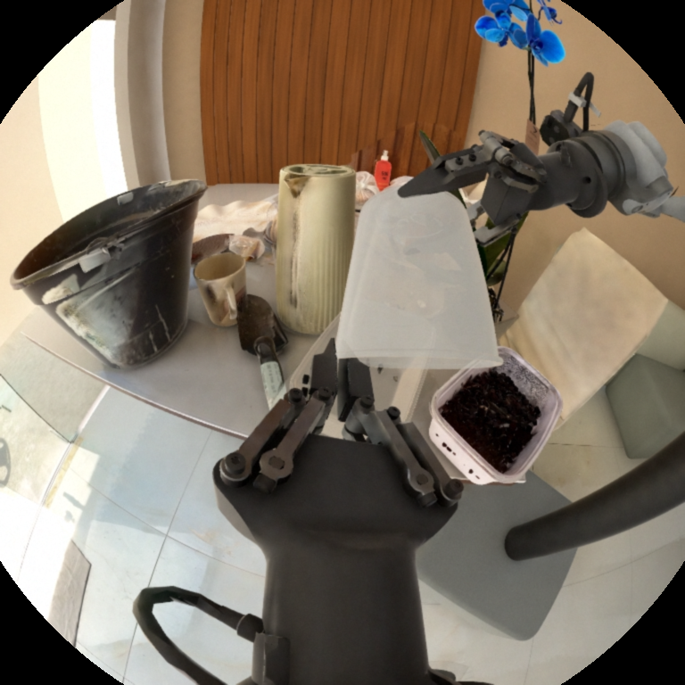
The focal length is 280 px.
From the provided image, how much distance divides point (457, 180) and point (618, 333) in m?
0.886

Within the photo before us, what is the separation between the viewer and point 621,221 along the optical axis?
2.794 ft

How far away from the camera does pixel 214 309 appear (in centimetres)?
43.1

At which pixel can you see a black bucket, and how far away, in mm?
(86,284), 223 mm

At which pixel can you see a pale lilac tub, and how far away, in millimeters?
(546, 392), 340 millimeters

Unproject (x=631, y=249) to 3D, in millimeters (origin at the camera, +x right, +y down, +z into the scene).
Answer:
(1651, -532, 913)

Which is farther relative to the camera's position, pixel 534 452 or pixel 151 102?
pixel 151 102

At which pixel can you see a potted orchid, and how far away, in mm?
(532,137), 256 mm

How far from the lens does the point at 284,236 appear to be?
36.2 cm

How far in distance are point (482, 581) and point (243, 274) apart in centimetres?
102.3

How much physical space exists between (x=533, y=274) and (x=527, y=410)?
50.20 inches

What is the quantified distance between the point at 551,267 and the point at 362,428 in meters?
1.050

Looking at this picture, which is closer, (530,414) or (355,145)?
(530,414)

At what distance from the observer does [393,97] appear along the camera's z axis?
0.819 m

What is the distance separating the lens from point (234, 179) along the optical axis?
1195mm

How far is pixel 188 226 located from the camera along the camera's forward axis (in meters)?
0.330

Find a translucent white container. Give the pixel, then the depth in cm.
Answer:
[398,308], 13.8 cm

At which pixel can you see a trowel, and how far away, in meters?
[262, 323], 0.463 meters

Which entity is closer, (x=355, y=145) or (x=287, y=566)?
(x=287, y=566)

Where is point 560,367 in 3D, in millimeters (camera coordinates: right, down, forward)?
(747, 87, 753)

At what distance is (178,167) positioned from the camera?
1.181m

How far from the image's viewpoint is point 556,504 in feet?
2.305
